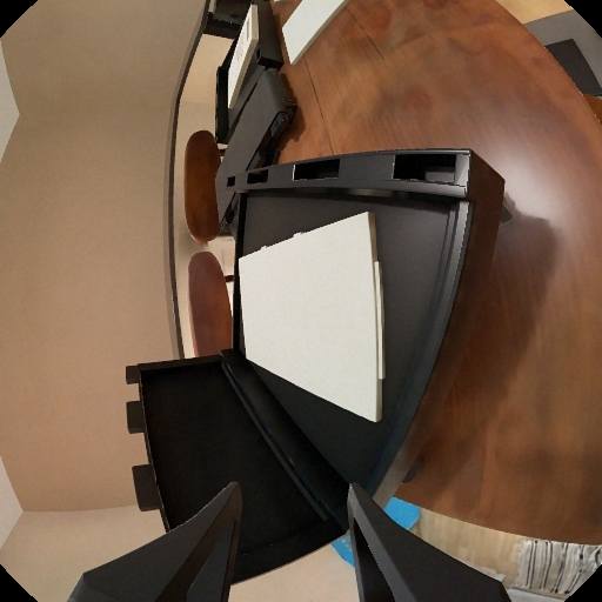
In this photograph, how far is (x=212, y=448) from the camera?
296 mm

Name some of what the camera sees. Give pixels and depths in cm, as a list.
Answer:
- white panel (321,13): 29.7 cm
- black base tray (415,233): 16.7 cm

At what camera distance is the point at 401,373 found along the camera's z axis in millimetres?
186

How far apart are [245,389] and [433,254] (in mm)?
326

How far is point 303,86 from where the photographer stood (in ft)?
1.275

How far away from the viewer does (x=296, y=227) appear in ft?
0.945

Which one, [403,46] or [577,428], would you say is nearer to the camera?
[577,428]

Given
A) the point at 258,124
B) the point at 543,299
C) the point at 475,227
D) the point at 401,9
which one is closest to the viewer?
the point at 475,227

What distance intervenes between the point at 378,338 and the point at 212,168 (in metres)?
0.844

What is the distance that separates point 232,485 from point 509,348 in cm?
22.4

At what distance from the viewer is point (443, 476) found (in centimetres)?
23.3

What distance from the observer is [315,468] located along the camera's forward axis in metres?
0.266

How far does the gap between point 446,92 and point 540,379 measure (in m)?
0.277

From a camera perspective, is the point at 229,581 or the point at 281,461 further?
the point at 281,461

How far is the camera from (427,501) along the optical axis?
0.813 feet

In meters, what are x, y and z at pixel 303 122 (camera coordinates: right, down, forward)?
(0.005, -0.303, 0.402)

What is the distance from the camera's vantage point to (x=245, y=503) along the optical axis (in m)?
0.230

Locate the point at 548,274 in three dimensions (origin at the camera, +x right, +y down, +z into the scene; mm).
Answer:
(188, -20, 149)
